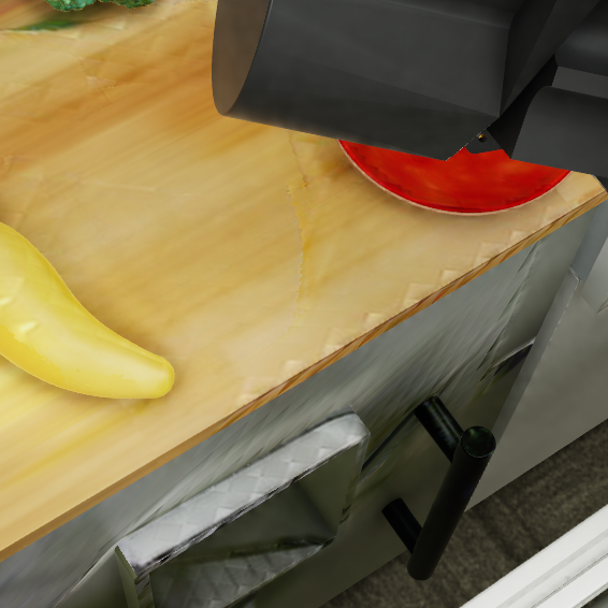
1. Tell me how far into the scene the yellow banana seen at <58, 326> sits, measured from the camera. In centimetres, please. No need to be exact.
43
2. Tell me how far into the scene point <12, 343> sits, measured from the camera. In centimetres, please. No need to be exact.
43
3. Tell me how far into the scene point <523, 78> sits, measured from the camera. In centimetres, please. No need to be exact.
26
